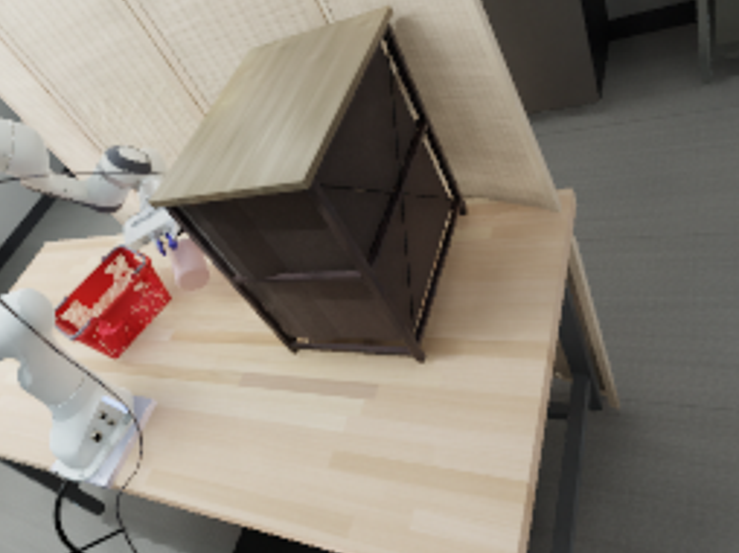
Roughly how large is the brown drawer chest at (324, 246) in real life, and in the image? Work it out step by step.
True span ≈ 61.7 cm
Edge pixels: (249, 50), (365, 354)
Span in the image = √((365 − 249)² + (354 − 50)²) = 325 px
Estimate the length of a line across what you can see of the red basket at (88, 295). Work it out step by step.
True span ≈ 24.8 cm
Edge pixels: (79, 341), (150, 264)
Span in the image = √((150 − 79)² + (341 − 264)²) = 105 px
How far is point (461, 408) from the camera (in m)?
0.994
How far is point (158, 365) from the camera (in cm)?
145.2
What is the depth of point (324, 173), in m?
0.859
